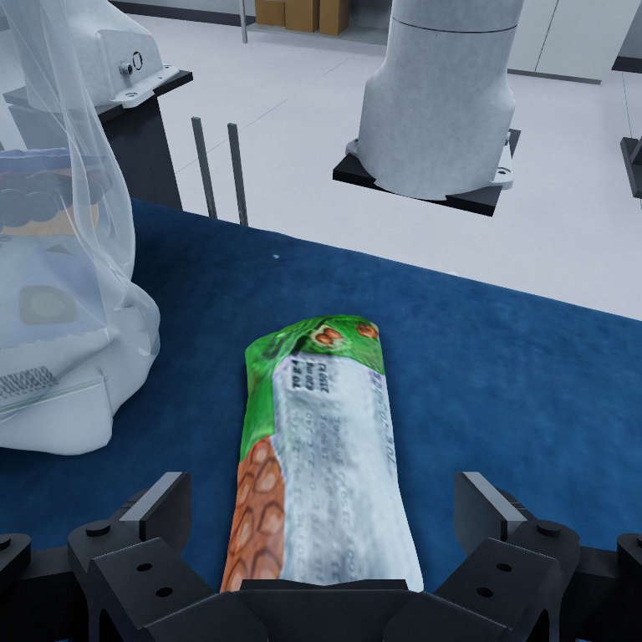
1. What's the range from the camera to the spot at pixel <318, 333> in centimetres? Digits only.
27.7
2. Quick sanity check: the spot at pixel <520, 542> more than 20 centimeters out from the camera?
no
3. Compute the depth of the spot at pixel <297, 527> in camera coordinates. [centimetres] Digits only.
19.0
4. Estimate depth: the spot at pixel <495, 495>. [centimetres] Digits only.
12.1
